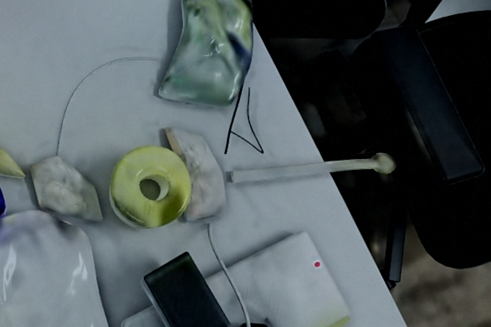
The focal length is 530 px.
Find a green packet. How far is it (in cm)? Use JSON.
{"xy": [198, 60], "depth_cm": 63.3}
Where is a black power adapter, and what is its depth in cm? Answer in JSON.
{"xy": [199, 319], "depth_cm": 49.1}
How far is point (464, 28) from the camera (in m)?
1.132
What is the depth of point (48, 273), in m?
0.519
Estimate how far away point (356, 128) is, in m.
1.010
